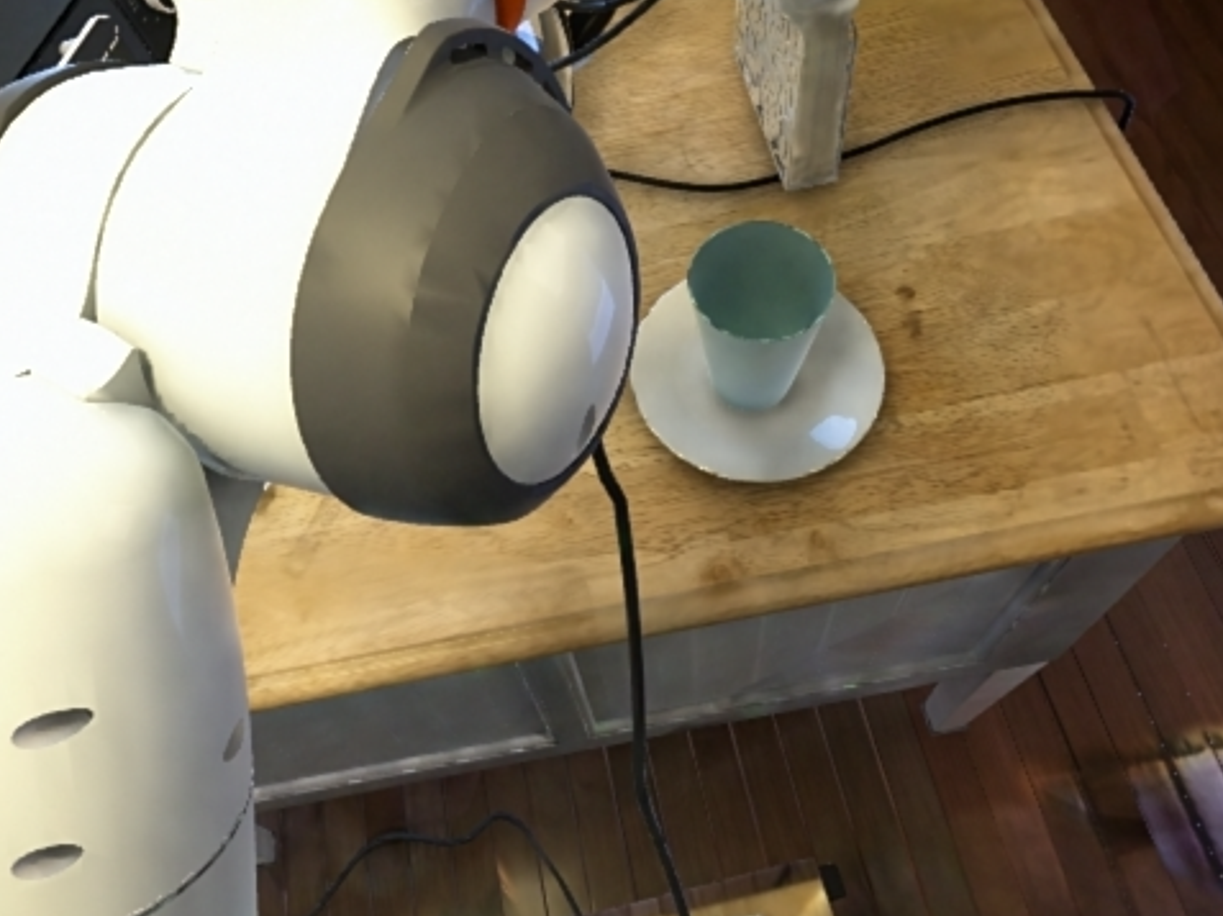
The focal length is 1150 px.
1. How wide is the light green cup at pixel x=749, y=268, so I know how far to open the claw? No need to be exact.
approximately 0.08 m
